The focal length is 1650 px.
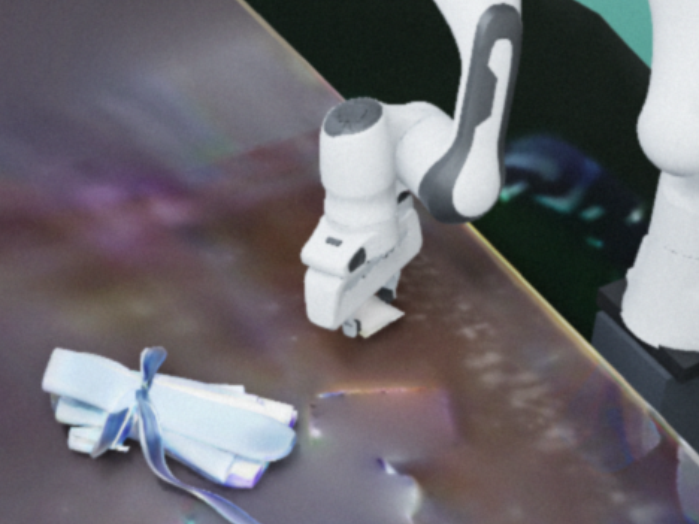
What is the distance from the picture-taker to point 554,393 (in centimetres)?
201.7

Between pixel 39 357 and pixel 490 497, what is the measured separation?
1.910 ft

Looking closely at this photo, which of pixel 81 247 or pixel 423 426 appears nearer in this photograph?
pixel 423 426

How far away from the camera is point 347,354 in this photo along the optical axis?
2.054m

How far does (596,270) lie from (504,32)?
4.843 ft

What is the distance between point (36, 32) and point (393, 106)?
0.871 metres

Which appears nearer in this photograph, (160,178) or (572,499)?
(572,499)

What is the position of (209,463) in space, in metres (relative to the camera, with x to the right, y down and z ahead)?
(-0.158, 0.228, 1.858)

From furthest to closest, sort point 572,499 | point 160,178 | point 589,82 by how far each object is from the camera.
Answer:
point 589,82
point 160,178
point 572,499

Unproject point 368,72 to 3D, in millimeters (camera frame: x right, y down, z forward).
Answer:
(43, -439, 3813)

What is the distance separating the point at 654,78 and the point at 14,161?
951 millimetres

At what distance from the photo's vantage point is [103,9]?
8.655 feet

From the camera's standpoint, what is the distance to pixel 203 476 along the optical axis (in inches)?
74.44

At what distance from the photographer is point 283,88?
2.488 m

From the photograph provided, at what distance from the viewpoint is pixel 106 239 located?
220.4cm

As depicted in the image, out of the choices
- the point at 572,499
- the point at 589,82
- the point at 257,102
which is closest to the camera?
the point at 572,499

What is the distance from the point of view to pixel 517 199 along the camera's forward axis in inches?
136.50

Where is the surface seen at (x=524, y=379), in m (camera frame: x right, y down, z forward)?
(0.216, 0.145, 2.032)

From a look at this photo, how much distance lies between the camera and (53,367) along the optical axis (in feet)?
6.200

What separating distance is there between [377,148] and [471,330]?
1.073 feet

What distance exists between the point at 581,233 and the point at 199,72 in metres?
1.116

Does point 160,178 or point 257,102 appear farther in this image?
point 257,102

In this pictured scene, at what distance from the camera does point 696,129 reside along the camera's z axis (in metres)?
1.791
